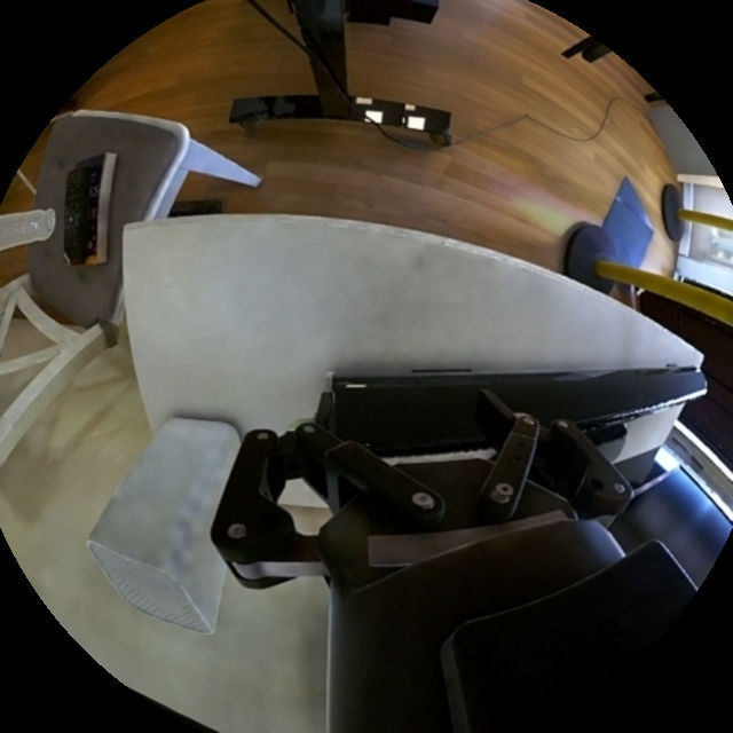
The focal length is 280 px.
Operator: In this picture, how far from the camera is the point at (443, 166)?
A: 688 mm B: 315 mm C: 465 mm
Robot: A
Operator: Quick one: the black remote control at (79, 249) nearer the lens than the white chair at (99, 336)?
A: No B: Yes
Robot: B
Operator: From the camera's point of view, which is nearer: the purple book at (96, 233) or the white router box at (159, 511)?
A: the white router box B: the purple book
Robot: A
Operator: Depth reading at the post at (593, 259)?
A: 8196 mm B: 1705 mm C: 778 mm D: 3738 mm
Robot: C
Operator: Give me the depth of the point at (488, 129).
A: 379 mm B: 231 mm C: 622 mm
Robot: C
Operator: What's the spatial distance between the white chair at (99, 336) and the point at (482, 455)?
A: 354 mm B: 673 mm C: 1280 mm D: 2434 mm
Robot: B
Operator: Depth to the point at (497, 375), please.
A: 437 mm B: 247 mm
Robot: B
Operator: how much further is the point at (482, 455) than the point at (210, 363) from the cam
A: 30 mm B: 90 mm C: 43 mm D: 62 mm
Robot: B
